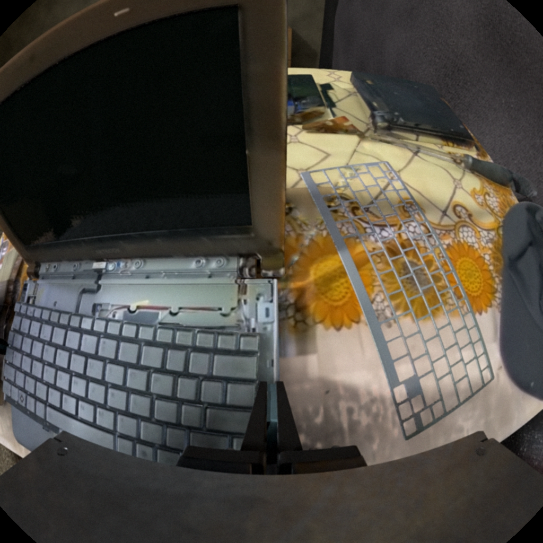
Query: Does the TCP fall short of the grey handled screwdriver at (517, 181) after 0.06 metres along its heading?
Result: Yes
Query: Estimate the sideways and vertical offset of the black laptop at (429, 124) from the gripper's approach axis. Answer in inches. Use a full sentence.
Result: The alignment correction needed for the black laptop at (429, 124) in the end effector's frame is 9.1 inches right and 11.5 inches up.
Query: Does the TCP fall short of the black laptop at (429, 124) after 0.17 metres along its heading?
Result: No
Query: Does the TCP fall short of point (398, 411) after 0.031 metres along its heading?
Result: No
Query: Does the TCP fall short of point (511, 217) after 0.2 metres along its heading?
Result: No
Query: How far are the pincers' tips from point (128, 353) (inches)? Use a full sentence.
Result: Measured from the fingertips, point (128, 353) is 3.9 inches away.
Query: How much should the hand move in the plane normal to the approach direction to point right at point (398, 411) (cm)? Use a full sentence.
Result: To line the gripper up with point (398, 411) in its own frame, it should move 9.4 centimetres right and 2.6 centimetres down.
